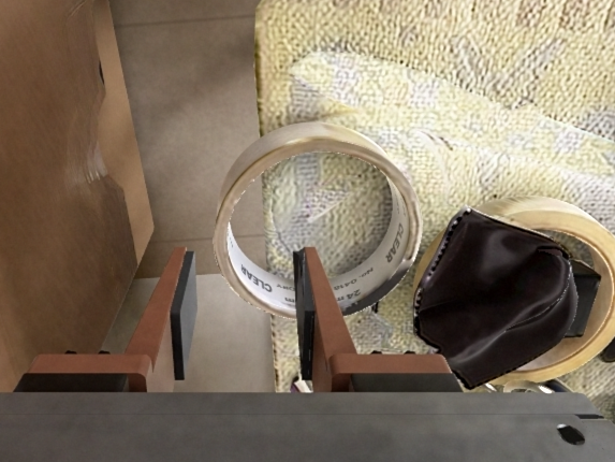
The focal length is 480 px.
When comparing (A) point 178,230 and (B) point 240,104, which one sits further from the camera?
(A) point 178,230

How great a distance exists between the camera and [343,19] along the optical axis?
0.666 ft

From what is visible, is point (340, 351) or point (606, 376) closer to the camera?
point (340, 351)

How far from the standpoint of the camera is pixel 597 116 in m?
0.237

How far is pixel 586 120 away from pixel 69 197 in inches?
23.26

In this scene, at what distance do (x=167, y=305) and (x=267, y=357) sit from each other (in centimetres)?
83.4

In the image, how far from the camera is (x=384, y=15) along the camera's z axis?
20.4cm

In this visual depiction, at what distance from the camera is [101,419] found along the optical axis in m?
0.094

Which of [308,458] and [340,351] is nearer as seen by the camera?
[308,458]

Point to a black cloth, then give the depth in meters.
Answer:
[469,294], 0.243 meters

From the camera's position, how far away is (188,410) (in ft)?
0.319

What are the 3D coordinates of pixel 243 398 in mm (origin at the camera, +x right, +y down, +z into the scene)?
(-14, 33, 101)

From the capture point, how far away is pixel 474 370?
27.0 centimetres

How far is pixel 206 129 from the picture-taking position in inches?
40.39

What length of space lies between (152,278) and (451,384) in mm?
1151

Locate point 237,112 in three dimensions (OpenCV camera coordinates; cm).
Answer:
(-15.5, -26.1, 101.6)

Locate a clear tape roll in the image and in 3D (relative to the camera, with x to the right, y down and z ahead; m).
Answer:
[263,290], at (-0.023, 0.028, 0.238)

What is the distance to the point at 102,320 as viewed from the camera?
0.719 metres

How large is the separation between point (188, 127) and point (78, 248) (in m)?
0.457
